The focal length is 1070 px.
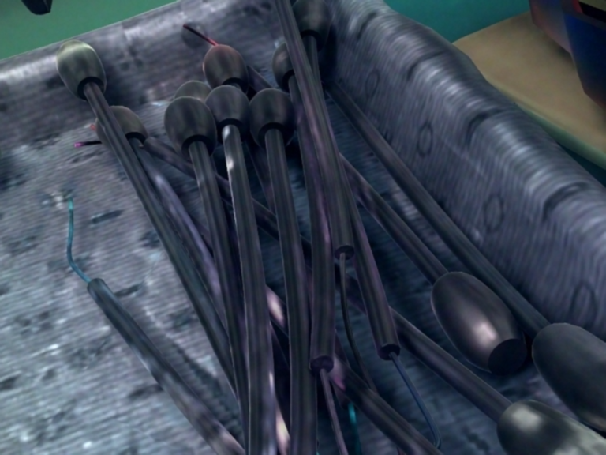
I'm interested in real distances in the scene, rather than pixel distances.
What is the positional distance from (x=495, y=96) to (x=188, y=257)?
8.9 centimetres

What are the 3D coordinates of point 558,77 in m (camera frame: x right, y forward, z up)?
(0.078, 0.325, 0.046)

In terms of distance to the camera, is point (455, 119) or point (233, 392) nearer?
point (233, 392)

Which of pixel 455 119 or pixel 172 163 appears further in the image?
pixel 172 163

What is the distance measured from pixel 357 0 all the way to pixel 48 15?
0.264 meters

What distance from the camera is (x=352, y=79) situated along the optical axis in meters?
0.338

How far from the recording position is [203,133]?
297mm

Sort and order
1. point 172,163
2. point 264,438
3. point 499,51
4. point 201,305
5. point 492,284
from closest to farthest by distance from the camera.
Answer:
point 264,438, point 492,284, point 201,305, point 172,163, point 499,51

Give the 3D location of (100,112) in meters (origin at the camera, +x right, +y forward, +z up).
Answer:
(-0.064, 0.336, 0.036)

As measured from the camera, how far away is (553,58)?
33.6 centimetres

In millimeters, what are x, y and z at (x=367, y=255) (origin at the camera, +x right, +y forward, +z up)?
(15, 244, -6)

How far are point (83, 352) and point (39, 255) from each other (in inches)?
2.06

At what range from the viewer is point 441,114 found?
28.1cm

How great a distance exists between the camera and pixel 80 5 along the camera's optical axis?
56.2 cm

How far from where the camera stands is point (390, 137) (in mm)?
308

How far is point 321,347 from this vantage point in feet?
0.691

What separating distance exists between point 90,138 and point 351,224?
13.9 cm

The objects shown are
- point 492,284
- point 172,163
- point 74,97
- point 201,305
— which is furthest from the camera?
point 74,97

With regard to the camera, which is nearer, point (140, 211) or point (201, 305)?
point (201, 305)

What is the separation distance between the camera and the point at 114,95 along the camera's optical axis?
37.4 cm

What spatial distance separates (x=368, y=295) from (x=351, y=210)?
0.111 ft

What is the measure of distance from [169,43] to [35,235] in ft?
0.313

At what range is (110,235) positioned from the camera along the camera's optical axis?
308mm
